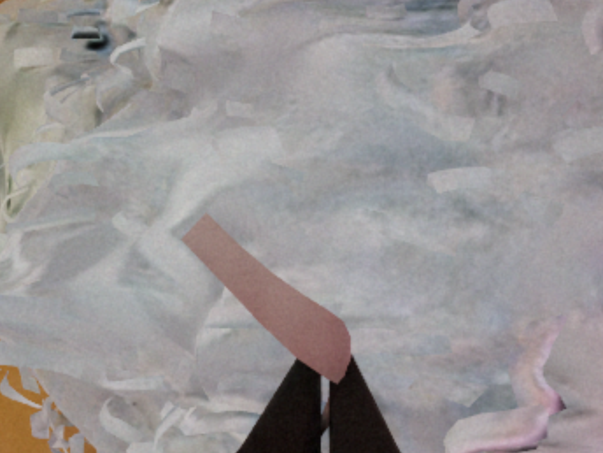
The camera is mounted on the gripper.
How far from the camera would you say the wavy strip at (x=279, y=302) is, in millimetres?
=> 87 millimetres
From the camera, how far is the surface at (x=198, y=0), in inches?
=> 6.7 inches
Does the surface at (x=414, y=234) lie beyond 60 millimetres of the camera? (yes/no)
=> Yes
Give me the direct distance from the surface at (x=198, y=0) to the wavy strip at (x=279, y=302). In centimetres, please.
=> 11.0 centimetres
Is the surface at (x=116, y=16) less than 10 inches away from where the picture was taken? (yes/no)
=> Yes
